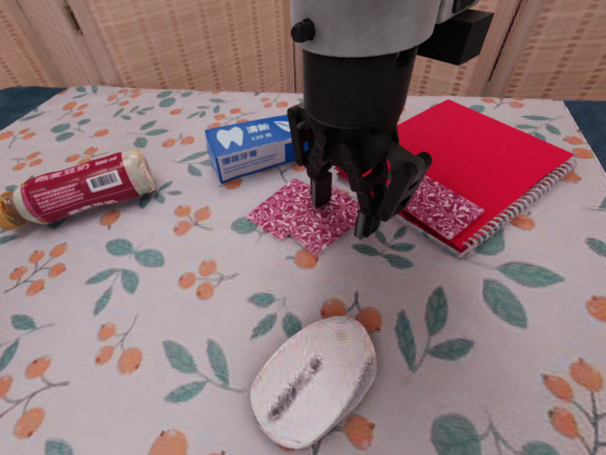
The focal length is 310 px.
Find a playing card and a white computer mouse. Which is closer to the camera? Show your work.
Playing card: at (302, 224), depth ~ 33.4 cm
White computer mouse: at (324, 393), depth ~ 20.1 cm
Depths: 20.1 < 33.4
Answer: white computer mouse
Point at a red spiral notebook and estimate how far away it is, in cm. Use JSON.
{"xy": [457, 134], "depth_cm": 38.8}
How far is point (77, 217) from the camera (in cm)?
38.5
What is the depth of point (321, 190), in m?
0.328
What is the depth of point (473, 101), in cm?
46.9
